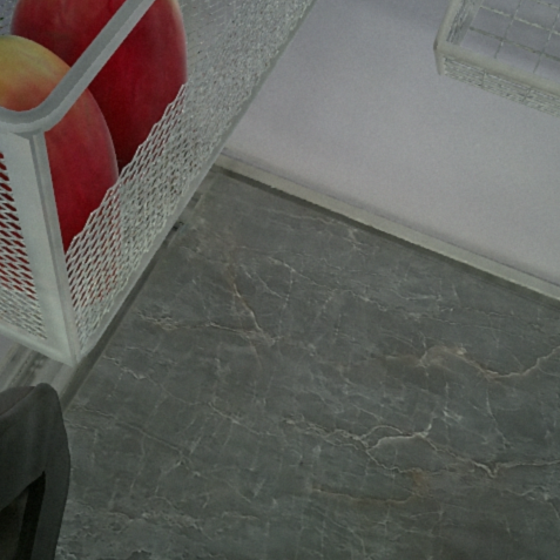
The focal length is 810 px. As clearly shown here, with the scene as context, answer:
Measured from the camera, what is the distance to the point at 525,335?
552 mm

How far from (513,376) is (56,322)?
15.69 inches

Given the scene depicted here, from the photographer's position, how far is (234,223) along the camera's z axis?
58.4cm

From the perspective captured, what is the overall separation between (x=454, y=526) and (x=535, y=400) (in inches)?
4.03

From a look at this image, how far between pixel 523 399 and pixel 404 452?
89 millimetres

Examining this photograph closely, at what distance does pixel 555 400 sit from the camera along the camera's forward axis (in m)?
0.530

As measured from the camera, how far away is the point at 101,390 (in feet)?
1.696

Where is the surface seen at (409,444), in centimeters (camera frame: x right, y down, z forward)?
(8.2, 10.4, 51.0)

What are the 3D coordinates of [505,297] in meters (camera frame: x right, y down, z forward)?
(0.159, 0.012, 0.566)

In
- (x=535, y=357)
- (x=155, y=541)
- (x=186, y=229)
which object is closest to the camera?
(x=155, y=541)

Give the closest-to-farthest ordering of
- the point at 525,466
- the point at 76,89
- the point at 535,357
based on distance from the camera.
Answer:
the point at 76,89, the point at 525,466, the point at 535,357

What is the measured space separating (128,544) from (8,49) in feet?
1.132

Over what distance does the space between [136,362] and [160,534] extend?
11.1cm

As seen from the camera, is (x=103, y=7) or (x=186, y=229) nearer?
(x=103, y=7)

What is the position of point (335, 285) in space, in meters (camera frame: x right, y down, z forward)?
(0.039, 0.004, 0.564)

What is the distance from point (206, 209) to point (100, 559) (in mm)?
249

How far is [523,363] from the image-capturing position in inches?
21.34

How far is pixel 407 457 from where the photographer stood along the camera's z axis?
0.506m

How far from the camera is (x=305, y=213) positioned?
0.592 metres

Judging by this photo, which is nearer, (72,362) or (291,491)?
(72,362)

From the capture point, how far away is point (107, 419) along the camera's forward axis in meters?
0.508

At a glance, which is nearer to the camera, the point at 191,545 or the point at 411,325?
the point at 191,545

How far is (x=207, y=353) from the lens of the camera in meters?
0.533
